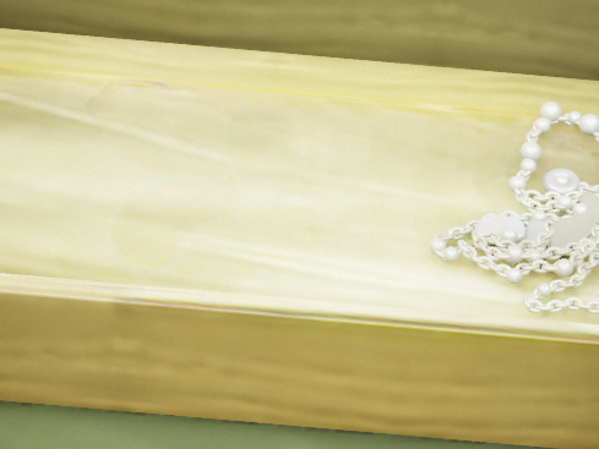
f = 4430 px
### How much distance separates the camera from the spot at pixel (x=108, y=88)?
Looks like 1232 millimetres.

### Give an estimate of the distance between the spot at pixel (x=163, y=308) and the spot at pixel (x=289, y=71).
About 144 millimetres apart.

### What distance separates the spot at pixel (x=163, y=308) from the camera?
Depth: 1119 millimetres.

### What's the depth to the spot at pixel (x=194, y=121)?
It's 1225 millimetres away.

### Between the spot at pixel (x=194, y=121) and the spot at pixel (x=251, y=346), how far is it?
116 millimetres

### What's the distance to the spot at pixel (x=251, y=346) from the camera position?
Close to 1126 millimetres.

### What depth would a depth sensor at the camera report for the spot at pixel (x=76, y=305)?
The camera is 1119 millimetres from the spot at pixel (x=76, y=305).

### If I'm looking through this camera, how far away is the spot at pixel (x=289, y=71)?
Roughly 1244 millimetres from the viewpoint.

